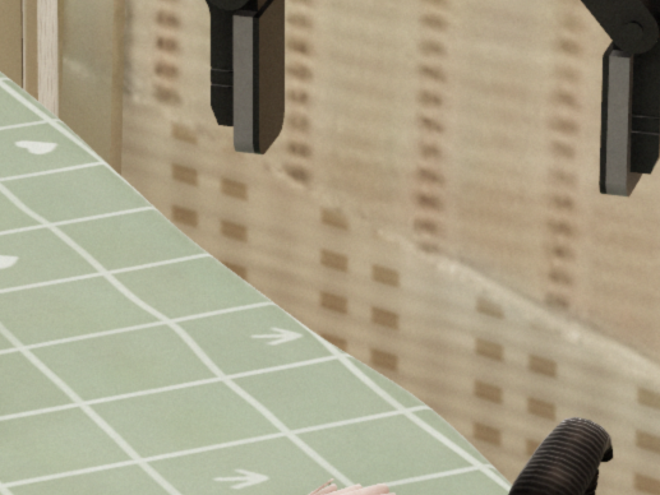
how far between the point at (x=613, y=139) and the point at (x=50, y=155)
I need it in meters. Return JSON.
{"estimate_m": 0.61}

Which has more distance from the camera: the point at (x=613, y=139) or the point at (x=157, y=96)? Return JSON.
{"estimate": "point at (x=157, y=96)"}

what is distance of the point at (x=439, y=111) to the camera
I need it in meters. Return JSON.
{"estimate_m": 1.89}

